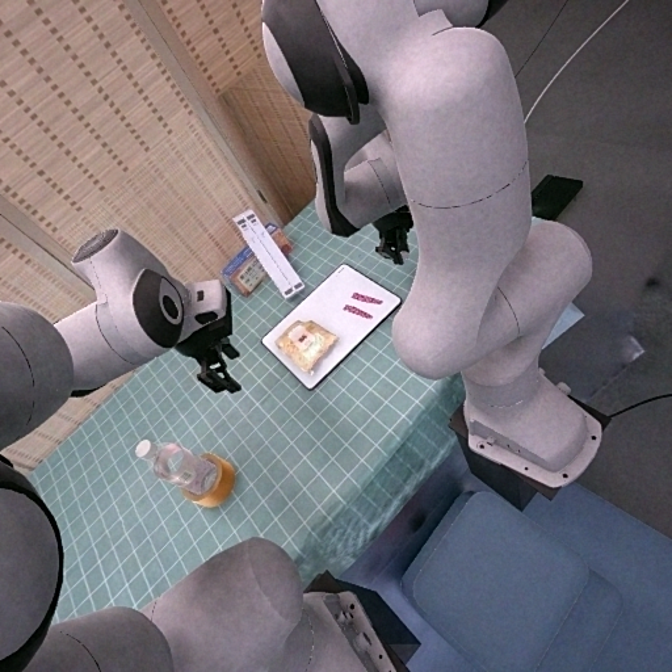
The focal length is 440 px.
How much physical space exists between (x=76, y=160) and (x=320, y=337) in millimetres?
640

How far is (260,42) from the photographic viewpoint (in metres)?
1.07

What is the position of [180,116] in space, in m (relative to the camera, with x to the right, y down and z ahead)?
(-0.363, -0.513, 1.027)

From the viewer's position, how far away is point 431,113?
12.60 inches

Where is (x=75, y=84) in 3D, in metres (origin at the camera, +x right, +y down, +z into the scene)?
(-0.517, -0.499, 0.873)

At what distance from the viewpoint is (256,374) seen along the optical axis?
1057 mm

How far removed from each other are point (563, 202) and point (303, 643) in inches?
75.96

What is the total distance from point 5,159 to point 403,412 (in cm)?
91.6

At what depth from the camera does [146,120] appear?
3.228 ft

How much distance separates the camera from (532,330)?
20.78 inches

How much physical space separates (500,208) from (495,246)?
0.04m

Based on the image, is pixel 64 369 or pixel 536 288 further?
pixel 536 288

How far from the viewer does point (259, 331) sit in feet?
3.72

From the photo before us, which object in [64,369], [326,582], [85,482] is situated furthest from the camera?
[85,482]

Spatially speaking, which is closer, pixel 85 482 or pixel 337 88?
pixel 337 88

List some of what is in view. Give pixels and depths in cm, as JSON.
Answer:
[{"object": "clear plastic bottle", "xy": [172, 463], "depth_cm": 79.0}, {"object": "long white slab", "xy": [269, 252], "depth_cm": 115.9}, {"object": "yellowish tape roll", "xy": [214, 499], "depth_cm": 88.0}, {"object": "small whiteboard", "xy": [349, 328], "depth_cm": 102.2}, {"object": "beige food bag", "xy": [295, 337], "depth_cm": 102.8}]

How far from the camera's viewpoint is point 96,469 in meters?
1.08

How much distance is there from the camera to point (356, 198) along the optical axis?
0.72 meters
